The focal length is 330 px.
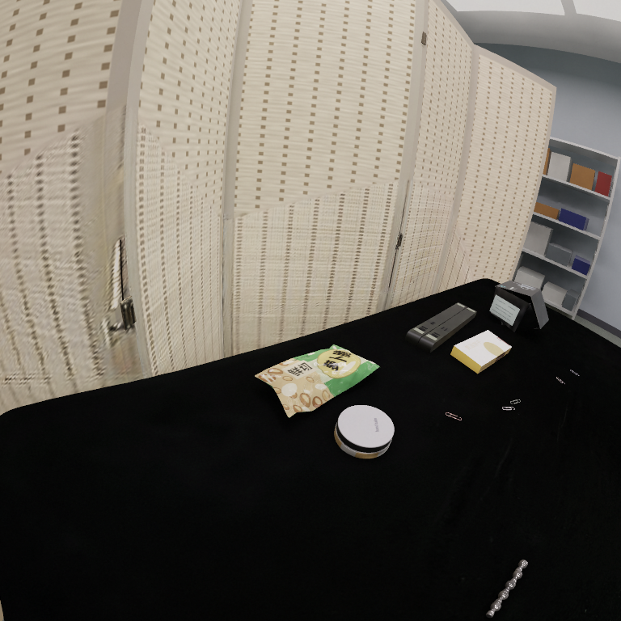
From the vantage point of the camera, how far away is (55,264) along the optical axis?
13.90 inches

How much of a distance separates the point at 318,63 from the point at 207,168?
42.1 cm

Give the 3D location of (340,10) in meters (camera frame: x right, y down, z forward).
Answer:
(0.090, -0.803, 0.606)

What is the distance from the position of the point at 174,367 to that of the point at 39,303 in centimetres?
29.1

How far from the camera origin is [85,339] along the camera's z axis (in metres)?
0.41

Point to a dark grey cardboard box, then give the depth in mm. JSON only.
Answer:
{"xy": [521, 305], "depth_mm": 690}

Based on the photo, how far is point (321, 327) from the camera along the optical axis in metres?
1.03

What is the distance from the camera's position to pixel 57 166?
29.3 centimetres

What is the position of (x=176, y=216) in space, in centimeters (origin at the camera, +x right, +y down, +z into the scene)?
(-23.2, -16.3, 51.6)

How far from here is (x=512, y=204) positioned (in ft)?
4.21

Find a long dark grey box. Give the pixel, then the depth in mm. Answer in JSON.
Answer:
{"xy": [445, 328], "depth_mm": 658}

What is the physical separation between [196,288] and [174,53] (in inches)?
19.00

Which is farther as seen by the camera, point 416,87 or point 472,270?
point 472,270

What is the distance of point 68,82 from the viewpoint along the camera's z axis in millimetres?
245

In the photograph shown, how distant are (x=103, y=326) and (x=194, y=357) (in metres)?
0.33

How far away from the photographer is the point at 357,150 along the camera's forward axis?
2.621 feet

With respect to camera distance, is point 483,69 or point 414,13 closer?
point 414,13

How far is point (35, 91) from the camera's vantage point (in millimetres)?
237

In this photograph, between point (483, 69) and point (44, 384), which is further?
point (483, 69)
